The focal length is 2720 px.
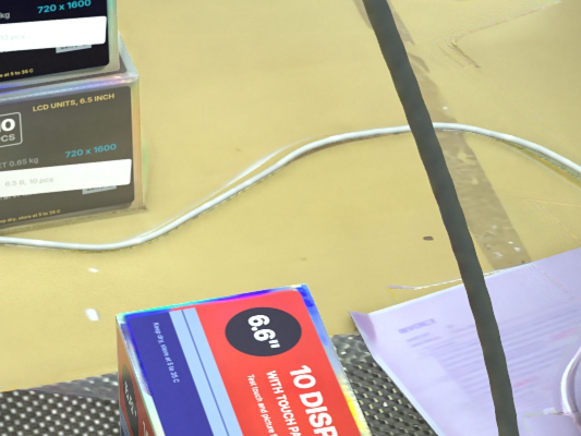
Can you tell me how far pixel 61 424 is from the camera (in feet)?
4.71

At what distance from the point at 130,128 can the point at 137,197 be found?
0.166ft

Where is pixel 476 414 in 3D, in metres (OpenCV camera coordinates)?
(0.099, 0.104, 1.443)

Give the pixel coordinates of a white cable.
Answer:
[123,244]

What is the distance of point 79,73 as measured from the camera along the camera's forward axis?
152.8cm

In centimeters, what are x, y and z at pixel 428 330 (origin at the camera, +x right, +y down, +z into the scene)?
(7.6, 6.2, 149.7)

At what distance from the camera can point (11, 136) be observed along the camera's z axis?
1.53 m

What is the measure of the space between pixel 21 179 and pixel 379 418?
262 millimetres

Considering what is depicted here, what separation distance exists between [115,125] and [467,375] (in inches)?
9.90

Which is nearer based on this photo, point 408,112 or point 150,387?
point 408,112

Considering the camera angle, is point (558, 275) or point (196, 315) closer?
point (196, 315)

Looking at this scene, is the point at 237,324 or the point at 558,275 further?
the point at 558,275

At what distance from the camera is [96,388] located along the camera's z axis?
1.46 metres

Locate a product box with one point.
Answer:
(79,140)

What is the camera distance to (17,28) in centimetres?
149.9

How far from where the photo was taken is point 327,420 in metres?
1.30

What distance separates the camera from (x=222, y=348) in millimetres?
1341

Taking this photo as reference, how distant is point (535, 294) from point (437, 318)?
0.196 feet

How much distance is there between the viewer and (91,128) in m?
1.54
